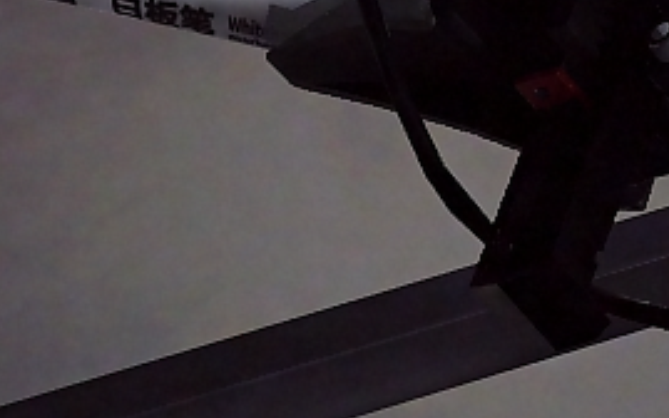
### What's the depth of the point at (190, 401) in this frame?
The point at (190, 401) sits 112.2 centimeters from the camera.

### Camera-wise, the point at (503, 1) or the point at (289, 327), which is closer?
Between the point at (503, 1) and the point at (289, 327), the one that comes first in depth is the point at (503, 1).

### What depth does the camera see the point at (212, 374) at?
Looking through the camera, the point at (212, 374) is about 112.6 centimeters away.

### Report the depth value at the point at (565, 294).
The z-distance from the camera to the point at (565, 294) is 54.4 centimeters.

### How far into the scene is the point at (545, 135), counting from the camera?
The distance between the camera and the point at (545, 135) comes out to 56.5 centimeters.

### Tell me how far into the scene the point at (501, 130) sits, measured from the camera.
From the look of it, the point at (501, 130) is 61.6 centimeters from the camera.

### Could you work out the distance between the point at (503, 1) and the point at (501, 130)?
As the crow flies, the point at (503, 1) to the point at (501, 130) is 4.7 centimeters.

